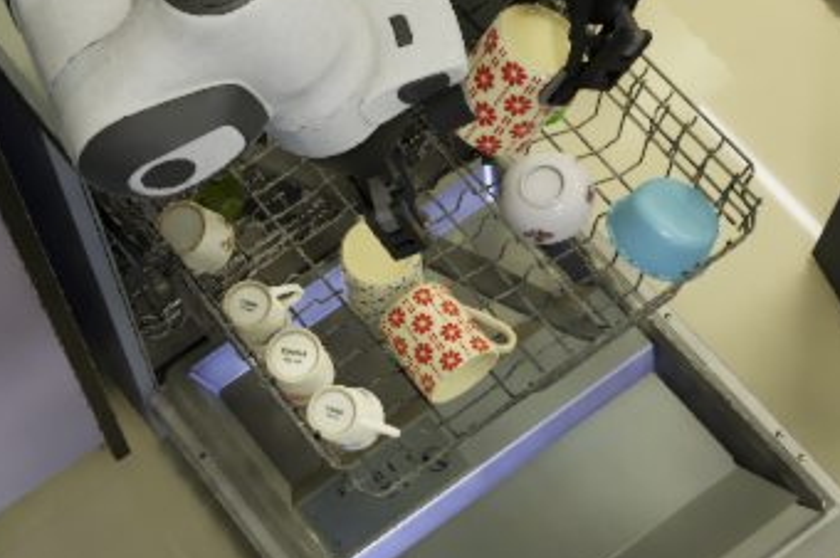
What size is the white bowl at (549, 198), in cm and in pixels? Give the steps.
Real size ≈ 9.3 cm
Edges: (513, 229), (580, 163)
Size in the image = √((580 − 513)² + (229 − 163)²) = 94 px
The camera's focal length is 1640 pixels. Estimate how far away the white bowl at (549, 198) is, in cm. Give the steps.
Depth = focal length × real size / size in the image = 1640 × 9.3 / 94 = 162.3 cm
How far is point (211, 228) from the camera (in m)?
1.658
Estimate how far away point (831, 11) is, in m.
2.317
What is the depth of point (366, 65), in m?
0.937
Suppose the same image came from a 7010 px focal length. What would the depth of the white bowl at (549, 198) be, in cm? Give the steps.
Depth = focal length × real size / size in the image = 7010 × 9.3 / 94 = 693.5 cm
